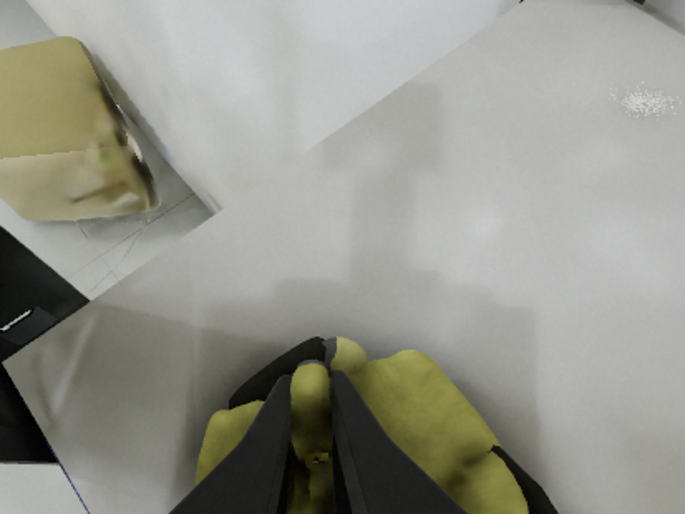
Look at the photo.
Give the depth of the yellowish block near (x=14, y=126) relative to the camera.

39.0 in, roughly.

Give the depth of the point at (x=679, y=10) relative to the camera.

9.0 in, roughly.

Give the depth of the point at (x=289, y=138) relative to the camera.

23.8 in, roughly.

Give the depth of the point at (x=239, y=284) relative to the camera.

6.0 in, roughly.

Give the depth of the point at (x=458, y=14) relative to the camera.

12.2 in, roughly.

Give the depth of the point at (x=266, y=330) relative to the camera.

5.7 in, roughly.

